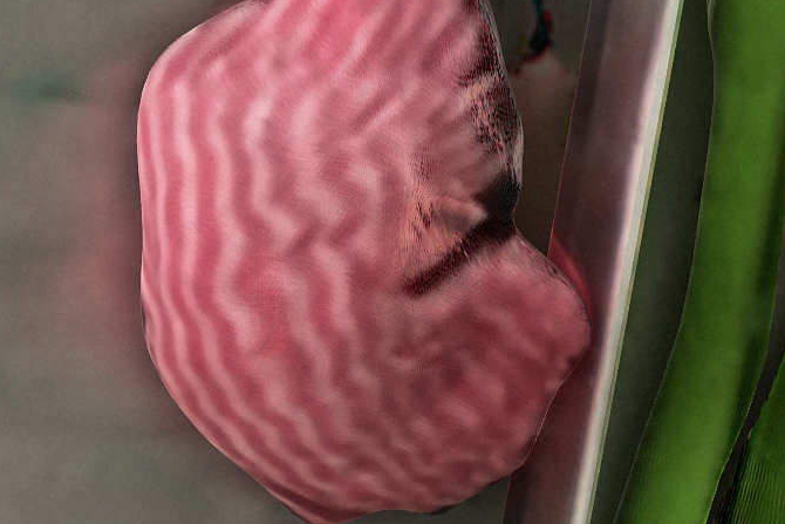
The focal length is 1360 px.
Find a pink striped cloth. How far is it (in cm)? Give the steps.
Pixel: (300, 237)
Opposite edges: (140, 284), (522, 164)
Size in the image = sqrt((522 - 140)^2 + (284 - 164)^2) = 400 px
True size: about 6.9 cm
Distance = focal length * true size / size in the image = 1360 * 6.9 / 400 = 23.5 cm
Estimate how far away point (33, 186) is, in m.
0.24
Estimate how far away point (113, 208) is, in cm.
24.6
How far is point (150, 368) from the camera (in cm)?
25.6
